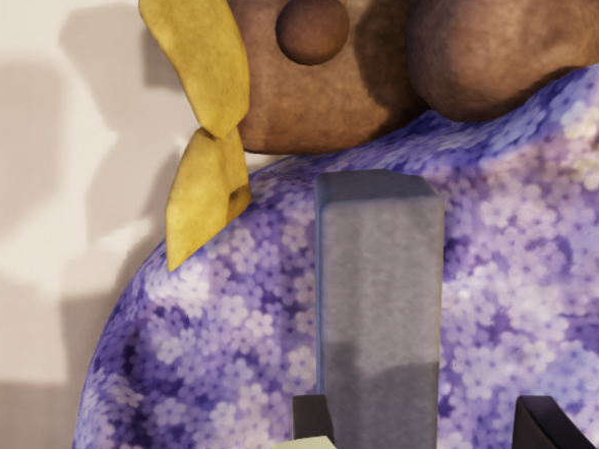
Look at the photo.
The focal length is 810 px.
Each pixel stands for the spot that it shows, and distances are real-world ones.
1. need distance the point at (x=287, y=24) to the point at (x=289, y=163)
6.1 centimetres.
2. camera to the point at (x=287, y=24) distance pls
23.4 centimetres.
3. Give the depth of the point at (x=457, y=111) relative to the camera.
22.5 centimetres.
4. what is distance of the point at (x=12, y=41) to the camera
28.4 centimetres.
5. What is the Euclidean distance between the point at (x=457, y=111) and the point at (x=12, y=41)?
15.9 centimetres.
